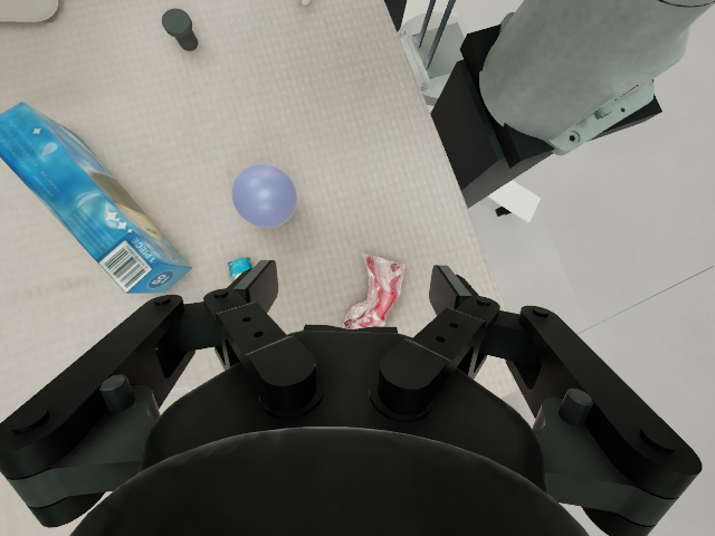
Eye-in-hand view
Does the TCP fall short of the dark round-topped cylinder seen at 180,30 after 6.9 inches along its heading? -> yes
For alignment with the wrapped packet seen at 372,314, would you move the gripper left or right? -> Hmm, right.
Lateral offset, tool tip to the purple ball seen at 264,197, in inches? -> Close to 3.4 inches left.
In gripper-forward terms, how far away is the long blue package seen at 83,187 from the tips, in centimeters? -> Approximately 11.0 centimeters.
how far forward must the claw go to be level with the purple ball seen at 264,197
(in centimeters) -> The purple ball seen at 264,197 is 11.2 centimeters ahead.
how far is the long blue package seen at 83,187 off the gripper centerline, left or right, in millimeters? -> For the long blue package seen at 83,187: 249 millimeters left.
